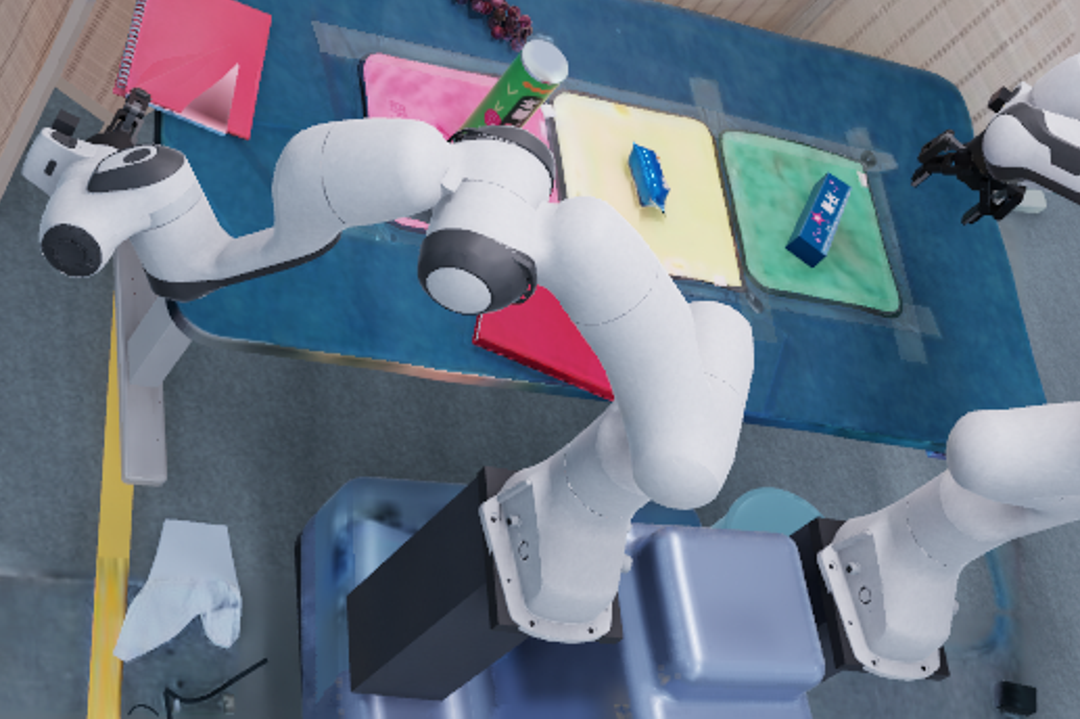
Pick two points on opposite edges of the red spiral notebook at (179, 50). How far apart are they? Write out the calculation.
Real span ~ 18.5 cm
Edge pixels: (127, 37), (261, 71)
Span in the image = sqrt((261 - 127)**2 + (71 - 37)**2) = 138 px
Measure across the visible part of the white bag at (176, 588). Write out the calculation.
Real span ~ 17.9 cm
Edge pixels: (176, 520), (176, 634)
Span in the image = 634 - 520 = 114 px
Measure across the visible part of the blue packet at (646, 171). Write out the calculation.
Real span ~ 9.9 cm
Edge pixels: (638, 144), (658, 211)
Span in the image = sqrt((658 - 638)**2 + (211 - 144)**2) = 70 px
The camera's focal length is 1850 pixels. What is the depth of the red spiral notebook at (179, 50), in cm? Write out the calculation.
Depth = focal length * real span / span in the image = 1850 * 18.5 / 138 = 248.0 cm
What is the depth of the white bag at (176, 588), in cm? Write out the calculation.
Depth = focal length * real span / span in the image = 1850 * 17.9 / 114 = 290.5 cm
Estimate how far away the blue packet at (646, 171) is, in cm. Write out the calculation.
Depth = focal length * real span / span in the image = 1850 * 9.9 / 70 = 261.6 cm
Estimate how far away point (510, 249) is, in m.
1.834
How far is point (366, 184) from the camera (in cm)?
185.6
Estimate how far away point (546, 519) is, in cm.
216.2
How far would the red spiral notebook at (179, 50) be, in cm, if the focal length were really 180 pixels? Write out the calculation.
Depth = focal length * real span / span in the image = 180 * 18.5 / 138 = 24.1 cm
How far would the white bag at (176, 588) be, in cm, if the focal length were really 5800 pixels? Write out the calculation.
Depth = focal length * real span / span in the image = 5800 * 17.9 / 114 = 910.7 cm
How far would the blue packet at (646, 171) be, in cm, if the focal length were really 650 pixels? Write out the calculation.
Depth = focal length * real span / span in the image = 650 * 9.9 / 70 = 91.9 cm
